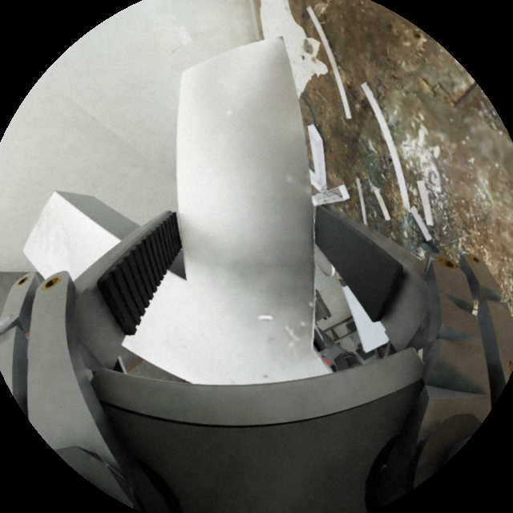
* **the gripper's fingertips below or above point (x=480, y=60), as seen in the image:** below
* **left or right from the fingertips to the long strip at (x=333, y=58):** right
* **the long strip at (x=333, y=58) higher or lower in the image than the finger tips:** higher
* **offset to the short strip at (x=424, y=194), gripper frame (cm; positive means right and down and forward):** 29.0, -1.8, 12.0
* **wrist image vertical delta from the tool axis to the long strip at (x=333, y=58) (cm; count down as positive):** -26.7
